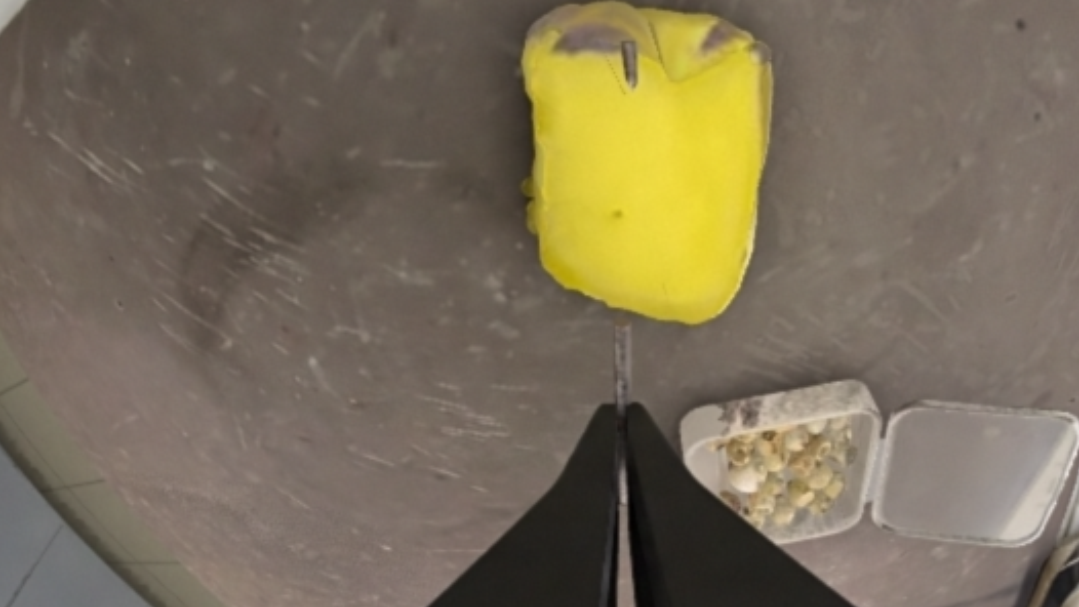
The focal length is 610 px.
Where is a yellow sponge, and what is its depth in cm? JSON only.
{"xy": [694, 169], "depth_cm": 11.8}
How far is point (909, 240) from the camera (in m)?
0.152
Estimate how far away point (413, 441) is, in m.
0.185
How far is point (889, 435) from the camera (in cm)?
16.3
